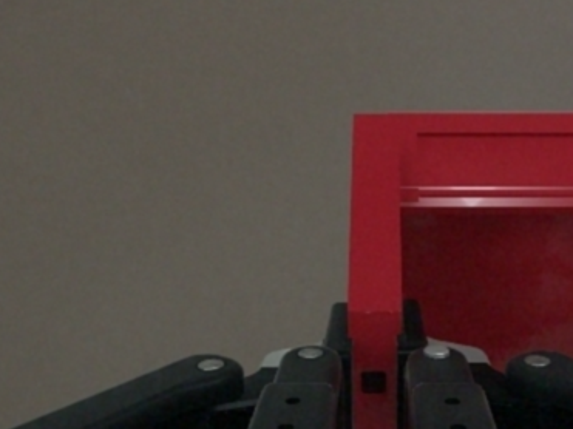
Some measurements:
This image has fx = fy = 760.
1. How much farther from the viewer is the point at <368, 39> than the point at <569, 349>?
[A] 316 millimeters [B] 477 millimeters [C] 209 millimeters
C
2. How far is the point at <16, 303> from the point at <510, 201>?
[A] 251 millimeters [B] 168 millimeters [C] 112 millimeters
A
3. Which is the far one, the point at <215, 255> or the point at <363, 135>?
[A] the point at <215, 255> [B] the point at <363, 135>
A
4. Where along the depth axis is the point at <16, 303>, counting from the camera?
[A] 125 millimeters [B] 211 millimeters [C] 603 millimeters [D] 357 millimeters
D
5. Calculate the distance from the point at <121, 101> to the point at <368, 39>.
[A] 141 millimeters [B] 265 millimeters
A
